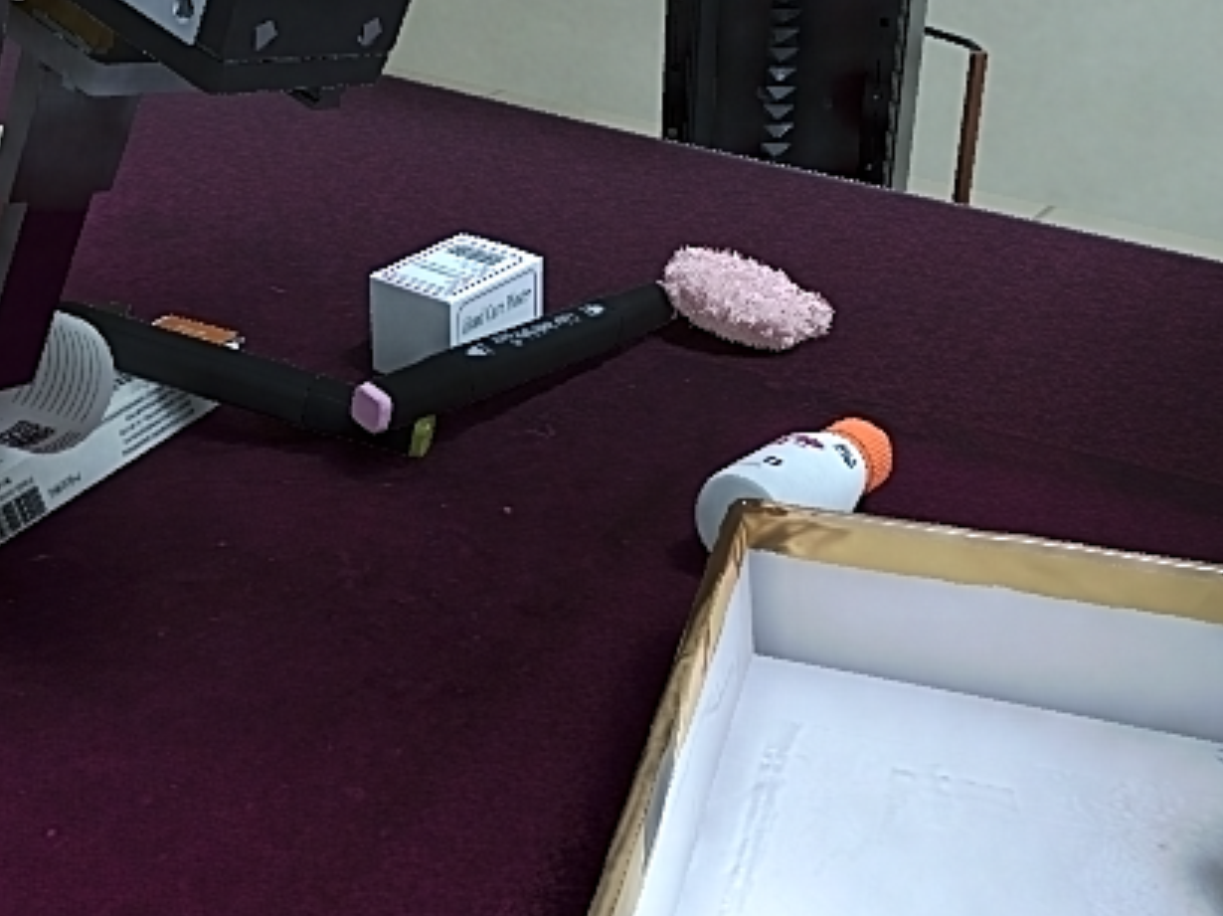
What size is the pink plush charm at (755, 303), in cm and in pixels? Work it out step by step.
Real size ≈ 5.7 cm
Edges: (665, 271), (825, 329)
Size in the image = sqrt((825 - 665)^2 + (329 - 271)^2) = 170 px
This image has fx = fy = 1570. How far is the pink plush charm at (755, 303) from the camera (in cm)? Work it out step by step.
Distance = focal length * real size / size in the image = 1570 * 5.7 / 170 = 52.6 cm
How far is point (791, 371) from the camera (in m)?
0.509
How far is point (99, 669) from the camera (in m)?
0.373
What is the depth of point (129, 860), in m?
0.316
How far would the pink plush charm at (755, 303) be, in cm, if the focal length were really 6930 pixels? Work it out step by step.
Distance = focal length * real size / size in the image = 6930 * 5.7 / 170 = 232.4 cm
